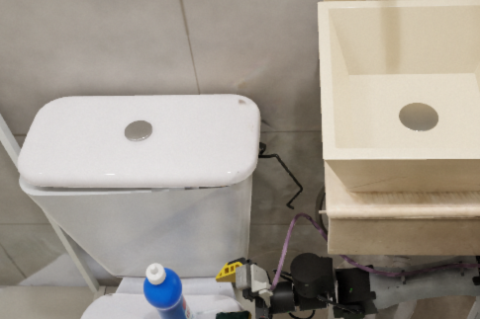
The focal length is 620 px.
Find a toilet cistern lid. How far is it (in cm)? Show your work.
Location: (95, 155)
Opposite edges: (23, 143), (259, 139)
Apparent size = √((259 − 23)² + (143 − 139)²) = 236 px
Real size ≈ 40.2 cm
Distance from the camera = focal length × real size ÷ apparent size = 620 × 40.2 ÷ 236 = 105.6 cm
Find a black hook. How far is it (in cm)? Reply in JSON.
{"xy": [284, 166], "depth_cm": 105.4}
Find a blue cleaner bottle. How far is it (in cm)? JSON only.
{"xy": [170, 309], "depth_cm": 106.9}
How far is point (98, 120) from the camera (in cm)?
107.8
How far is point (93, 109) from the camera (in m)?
1.097
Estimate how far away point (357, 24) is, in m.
0.886
